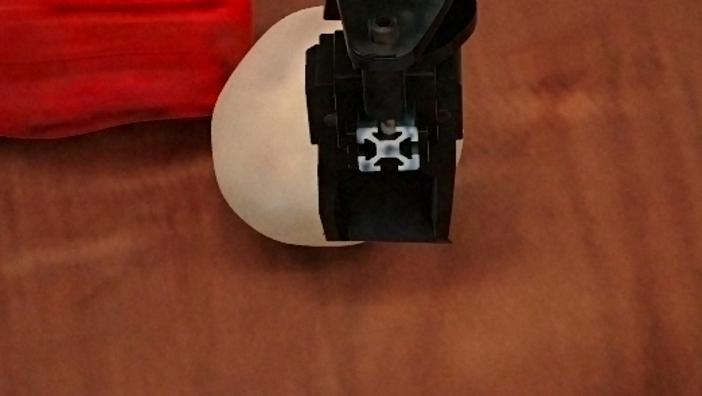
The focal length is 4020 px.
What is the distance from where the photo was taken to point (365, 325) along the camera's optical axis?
834 millimetres

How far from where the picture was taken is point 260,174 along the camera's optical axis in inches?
32.55

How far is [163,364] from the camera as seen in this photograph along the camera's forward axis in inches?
32.62

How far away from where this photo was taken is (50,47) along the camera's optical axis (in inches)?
33.45

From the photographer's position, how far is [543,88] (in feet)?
2.880

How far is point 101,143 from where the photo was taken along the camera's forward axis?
87.2cm

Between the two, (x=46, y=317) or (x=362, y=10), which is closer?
(x=362, y=10)

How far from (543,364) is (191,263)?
7.9 cm

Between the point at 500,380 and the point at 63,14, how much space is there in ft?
0.397

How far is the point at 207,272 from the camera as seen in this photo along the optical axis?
2.772 feet

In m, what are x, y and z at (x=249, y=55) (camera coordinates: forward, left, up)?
(0.842, 0.021, 0.030)

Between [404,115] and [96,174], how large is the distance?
186 millimetres

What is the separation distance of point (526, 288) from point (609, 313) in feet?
0.061

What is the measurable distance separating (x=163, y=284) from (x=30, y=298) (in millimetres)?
28

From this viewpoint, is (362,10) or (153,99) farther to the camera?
(153,99)

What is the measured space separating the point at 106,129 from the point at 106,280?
0.044 meters

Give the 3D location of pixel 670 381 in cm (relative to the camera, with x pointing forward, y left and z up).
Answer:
(82.0, -6.5, -3.8)

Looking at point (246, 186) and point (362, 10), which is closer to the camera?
point (362, 10)

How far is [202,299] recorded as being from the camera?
840 mm

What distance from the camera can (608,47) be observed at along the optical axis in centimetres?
88.5

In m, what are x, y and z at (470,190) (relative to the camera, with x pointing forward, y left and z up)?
(0.858, -0.025, 0.002)
